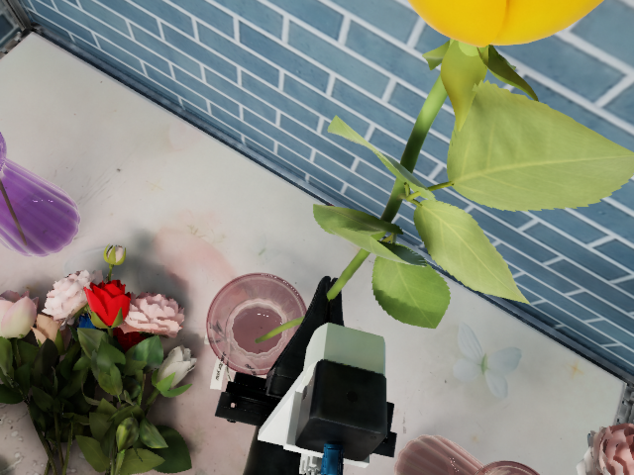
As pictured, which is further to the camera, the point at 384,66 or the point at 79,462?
the point at 79,462

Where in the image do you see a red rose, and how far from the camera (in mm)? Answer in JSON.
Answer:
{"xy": [103, 303], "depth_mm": 521}

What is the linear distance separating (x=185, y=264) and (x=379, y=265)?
0.478 metres

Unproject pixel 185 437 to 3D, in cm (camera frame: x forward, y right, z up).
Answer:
(57.1, -17.1, -26.2)

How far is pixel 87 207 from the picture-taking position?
64.9 cm

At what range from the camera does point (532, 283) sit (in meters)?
0.629

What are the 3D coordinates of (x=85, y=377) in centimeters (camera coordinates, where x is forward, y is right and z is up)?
(54.9, -29.0, -17.6)

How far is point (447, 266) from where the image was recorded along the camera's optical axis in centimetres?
18.1

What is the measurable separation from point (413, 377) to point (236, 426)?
0.257 metres

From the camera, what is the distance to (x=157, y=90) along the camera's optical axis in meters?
0.747

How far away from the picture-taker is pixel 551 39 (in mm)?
319

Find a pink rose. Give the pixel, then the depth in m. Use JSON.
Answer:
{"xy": [149, 306], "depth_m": 0.560}

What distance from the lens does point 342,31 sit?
417mm

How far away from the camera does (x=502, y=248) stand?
1.939 ft

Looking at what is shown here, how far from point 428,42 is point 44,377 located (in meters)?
0.571

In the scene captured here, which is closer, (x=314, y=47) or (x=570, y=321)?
(x=314, y=47)

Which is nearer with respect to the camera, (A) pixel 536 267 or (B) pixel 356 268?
(B) pixel 356 268

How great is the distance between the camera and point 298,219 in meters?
0.689

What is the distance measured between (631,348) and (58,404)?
78.4 centimetres
